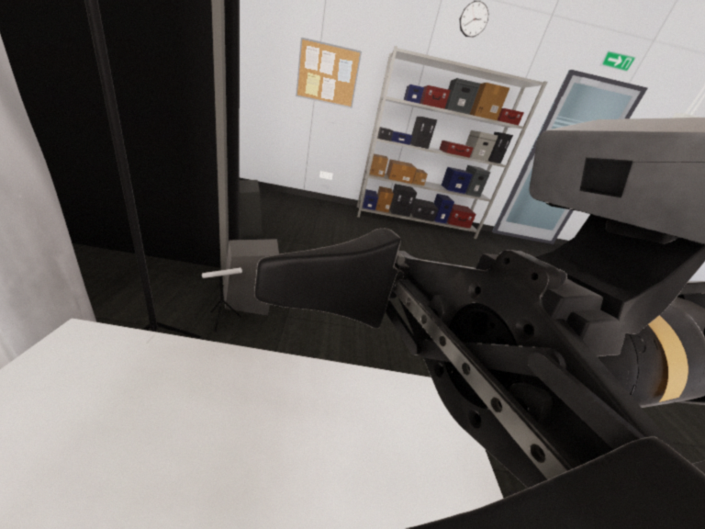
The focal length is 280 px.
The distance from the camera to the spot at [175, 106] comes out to 59.7 in.
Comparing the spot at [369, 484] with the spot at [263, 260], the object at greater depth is the spot at [369, 484].
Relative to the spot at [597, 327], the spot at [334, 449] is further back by 12.2 in.
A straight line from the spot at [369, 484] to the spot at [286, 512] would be 4.3 in long.
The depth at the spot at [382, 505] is 13.9 in.
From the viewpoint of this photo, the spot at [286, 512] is 12.8 in away.
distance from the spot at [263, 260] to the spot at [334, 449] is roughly 15.1 in
